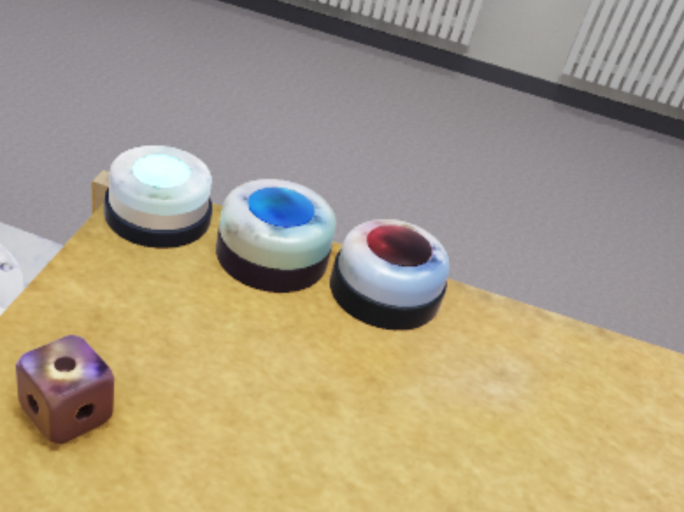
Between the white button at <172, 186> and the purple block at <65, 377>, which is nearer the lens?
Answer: The purple block
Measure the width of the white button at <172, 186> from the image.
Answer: 6.9 centimeters
